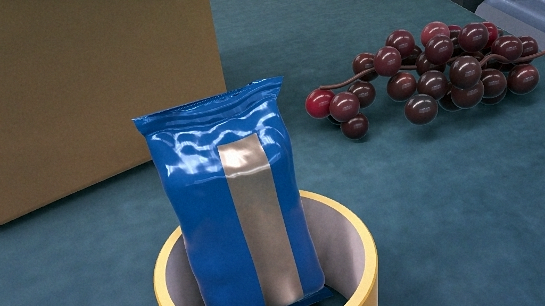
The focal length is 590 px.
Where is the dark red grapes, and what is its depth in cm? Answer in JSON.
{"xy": [443, 43], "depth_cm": 36.5}
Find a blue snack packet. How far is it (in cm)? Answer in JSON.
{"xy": [255, 254], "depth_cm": 23.0}
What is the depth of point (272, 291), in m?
0.238
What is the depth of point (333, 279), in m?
0.276
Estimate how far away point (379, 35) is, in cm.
50.4
